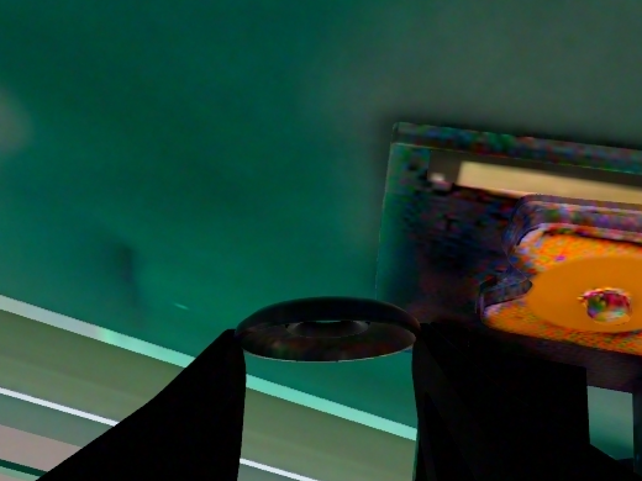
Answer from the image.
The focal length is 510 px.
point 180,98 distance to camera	0.15 m
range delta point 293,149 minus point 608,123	0.03 m
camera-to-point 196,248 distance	0.23 m
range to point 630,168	0.13 m
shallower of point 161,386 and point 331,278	point 331,278
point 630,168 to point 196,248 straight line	0.17 m
